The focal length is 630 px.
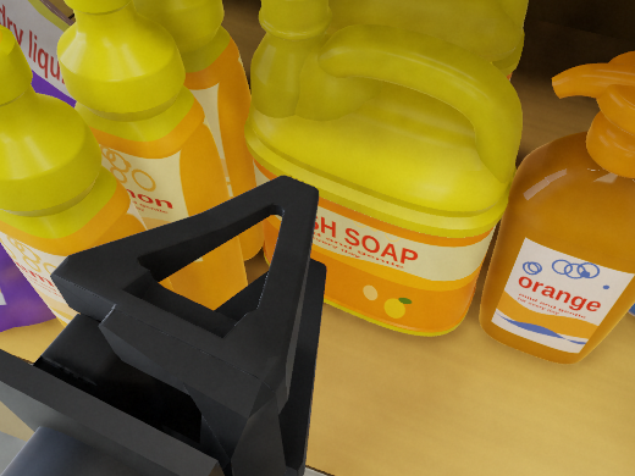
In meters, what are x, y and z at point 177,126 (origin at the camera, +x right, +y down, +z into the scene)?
(-0.063, -0.051, 0.291)

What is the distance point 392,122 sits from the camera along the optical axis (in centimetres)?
30.1

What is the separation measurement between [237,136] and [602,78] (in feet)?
0.627

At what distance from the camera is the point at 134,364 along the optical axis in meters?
0.168

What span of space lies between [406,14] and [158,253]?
257 millimetres

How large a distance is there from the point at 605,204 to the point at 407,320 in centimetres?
15.0

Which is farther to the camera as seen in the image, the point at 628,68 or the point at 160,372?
the point at 628,68

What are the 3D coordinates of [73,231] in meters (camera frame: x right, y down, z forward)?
(-0.096, -0.003, 0.256)

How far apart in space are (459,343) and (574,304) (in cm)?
9.5

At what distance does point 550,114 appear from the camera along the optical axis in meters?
0.539

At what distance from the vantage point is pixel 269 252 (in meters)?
0.423

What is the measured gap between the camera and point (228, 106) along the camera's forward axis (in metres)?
0.335

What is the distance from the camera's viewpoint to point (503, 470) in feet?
1.179

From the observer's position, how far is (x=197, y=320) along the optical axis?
0.167 m

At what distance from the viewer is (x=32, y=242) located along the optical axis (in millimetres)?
259

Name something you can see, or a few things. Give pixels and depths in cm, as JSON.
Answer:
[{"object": "orange pump soap bottle", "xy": [584, 281], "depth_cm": 31.6}, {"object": "yellow dish soap jug", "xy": [392, 145], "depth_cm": 30.1}]

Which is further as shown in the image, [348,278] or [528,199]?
[348,278]

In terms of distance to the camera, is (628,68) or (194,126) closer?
(628,68)
